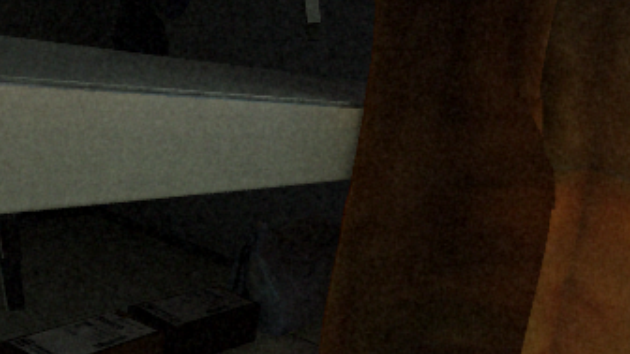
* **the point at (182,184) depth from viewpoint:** 33 cm.
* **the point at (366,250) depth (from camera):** 48 cm.
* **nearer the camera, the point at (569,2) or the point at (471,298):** The point at (471,298).
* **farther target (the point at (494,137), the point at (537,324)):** The point at (537,324).
